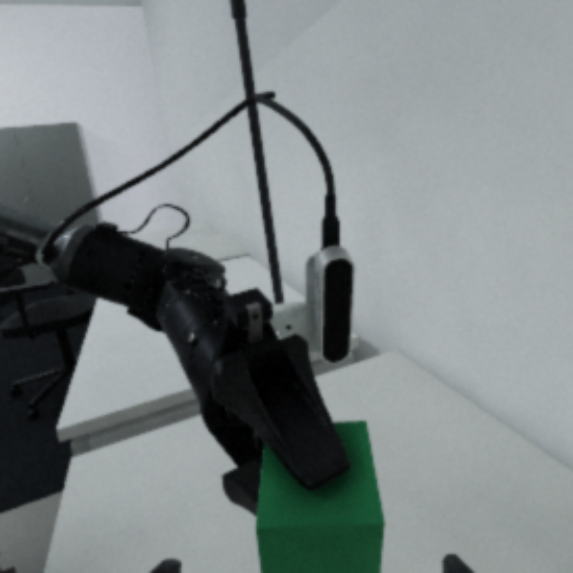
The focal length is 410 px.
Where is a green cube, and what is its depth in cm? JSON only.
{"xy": [305, 559], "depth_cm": 16.7}
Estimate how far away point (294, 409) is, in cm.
20.1
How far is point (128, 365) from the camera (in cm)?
92.5
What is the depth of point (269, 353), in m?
0.216
